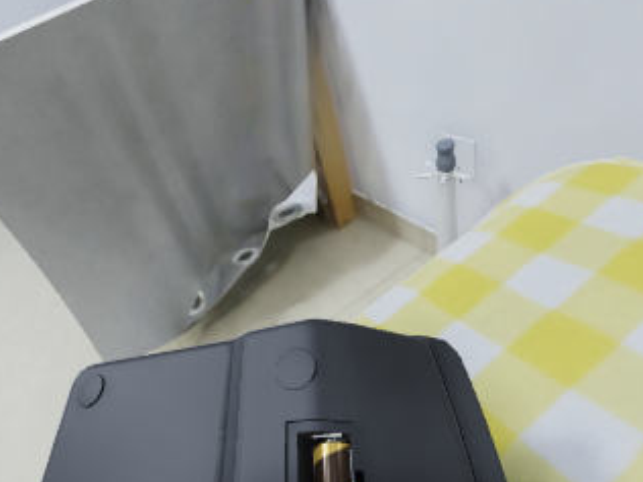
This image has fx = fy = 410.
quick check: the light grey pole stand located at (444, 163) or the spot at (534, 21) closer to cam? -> The spot at (534, 21)
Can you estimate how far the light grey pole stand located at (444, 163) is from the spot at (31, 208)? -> 786 millimetres
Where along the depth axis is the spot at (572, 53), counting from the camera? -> 600 millimetres
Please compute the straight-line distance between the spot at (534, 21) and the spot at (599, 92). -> 131 millimetres
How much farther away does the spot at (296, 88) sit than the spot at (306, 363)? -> 879 millimetres
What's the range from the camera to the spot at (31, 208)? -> 750 millimetres
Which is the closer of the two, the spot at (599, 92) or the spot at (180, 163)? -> The spot at (599, 92)
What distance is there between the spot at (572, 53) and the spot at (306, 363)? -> 655 millimetres
